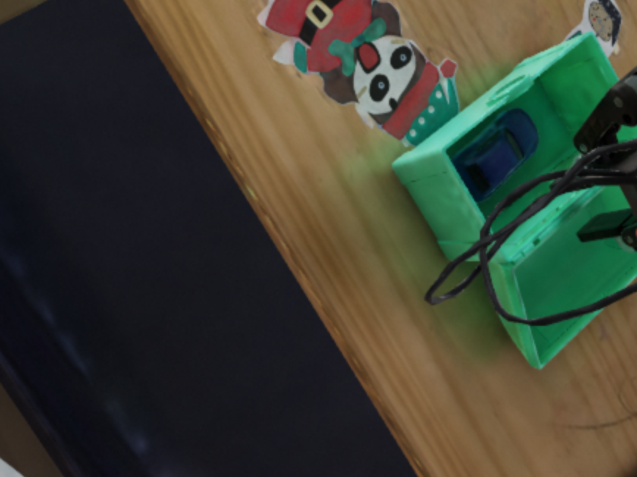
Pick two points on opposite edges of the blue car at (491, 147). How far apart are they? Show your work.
Physical size ≈ 3.1 cm
Opposite edges: (478, 133), (514, 171)
Size in the image = √((514 - 478)² + (171 - 133)²) = 52 px
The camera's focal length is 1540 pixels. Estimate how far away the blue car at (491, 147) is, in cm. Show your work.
Depth = focal length × physical size / size in the image = 1540 × 3.1 / 52 = 91.8 cm
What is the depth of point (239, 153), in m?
0.841
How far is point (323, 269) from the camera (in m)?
0.866
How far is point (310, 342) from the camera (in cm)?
144.0
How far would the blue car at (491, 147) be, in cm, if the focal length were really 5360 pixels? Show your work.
Depth = focal length × physical size / size in the image = 5360 × 3.1 / 52 = 319.5 cm
